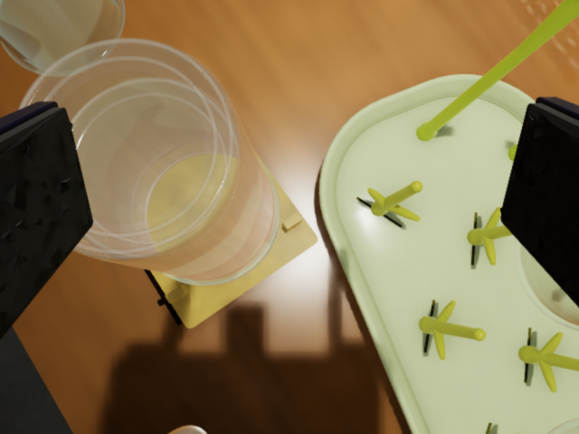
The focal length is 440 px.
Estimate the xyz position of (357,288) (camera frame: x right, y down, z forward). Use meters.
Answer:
(0.043, 0.045, 0.280)

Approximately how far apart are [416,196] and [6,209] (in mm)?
262

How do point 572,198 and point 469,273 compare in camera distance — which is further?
point 469,273

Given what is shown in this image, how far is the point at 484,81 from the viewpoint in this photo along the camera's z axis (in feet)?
0.739

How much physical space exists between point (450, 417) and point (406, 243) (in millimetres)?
112

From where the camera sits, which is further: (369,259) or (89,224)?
(369,259)

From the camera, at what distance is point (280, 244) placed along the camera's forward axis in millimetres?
309

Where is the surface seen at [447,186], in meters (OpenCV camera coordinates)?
(0.105, -0.020, 0.296)

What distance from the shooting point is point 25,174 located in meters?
0.070

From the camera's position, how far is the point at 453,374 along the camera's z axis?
0.282 meters

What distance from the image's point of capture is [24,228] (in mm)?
70

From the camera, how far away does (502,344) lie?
0.284m

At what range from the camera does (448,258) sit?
290 millimetres

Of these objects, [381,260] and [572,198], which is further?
[381,260]

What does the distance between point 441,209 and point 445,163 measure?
0.103ft

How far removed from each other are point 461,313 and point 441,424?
0.071 meters

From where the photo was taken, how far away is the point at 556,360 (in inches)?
10.00

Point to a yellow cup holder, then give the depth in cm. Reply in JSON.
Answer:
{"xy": [280, 253], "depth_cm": 30.9}
